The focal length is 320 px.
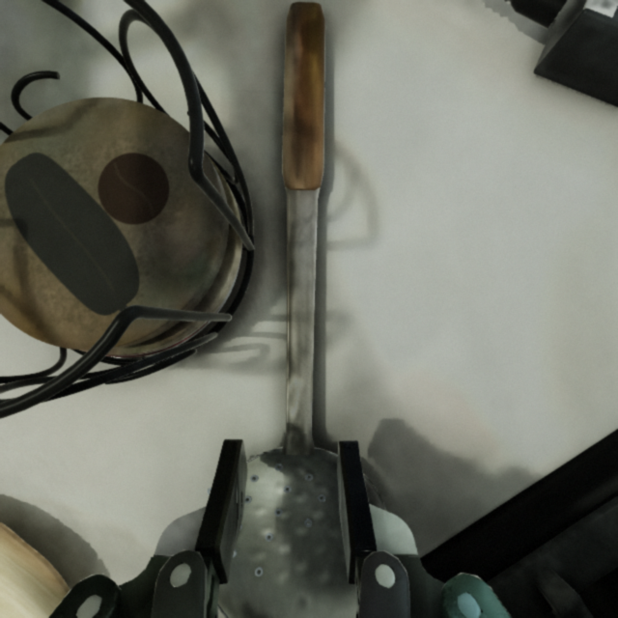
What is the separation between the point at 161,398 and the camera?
0.155 m

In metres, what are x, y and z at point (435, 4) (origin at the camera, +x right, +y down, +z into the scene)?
(0.067, -0.162, 0.168)

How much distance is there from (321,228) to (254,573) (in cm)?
16.4

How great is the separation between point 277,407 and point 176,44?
0.137 m

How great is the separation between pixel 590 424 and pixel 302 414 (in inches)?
5.35

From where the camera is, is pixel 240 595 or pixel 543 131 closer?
pixel 240 595

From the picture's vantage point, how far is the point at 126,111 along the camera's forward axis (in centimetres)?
12.4

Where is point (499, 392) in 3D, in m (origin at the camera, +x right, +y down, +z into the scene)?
(0.091, 0.040, 0.151)

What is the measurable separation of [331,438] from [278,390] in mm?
34

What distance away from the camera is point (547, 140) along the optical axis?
16.0 cm

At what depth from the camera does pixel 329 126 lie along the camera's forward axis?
0.164 m

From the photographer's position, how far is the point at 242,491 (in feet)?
0.379

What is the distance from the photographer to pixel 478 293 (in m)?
0.155

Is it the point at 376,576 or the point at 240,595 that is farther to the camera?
the point at 240,595

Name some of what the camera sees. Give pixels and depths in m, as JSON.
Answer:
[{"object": "brownish disc", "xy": [211, 302], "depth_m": 0.127}, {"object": "black wire holder", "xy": [13, 407], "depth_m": 0.072}]

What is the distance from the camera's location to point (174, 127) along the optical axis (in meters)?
0.123

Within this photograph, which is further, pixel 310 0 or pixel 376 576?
pixel 310 0

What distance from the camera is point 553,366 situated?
152 mm
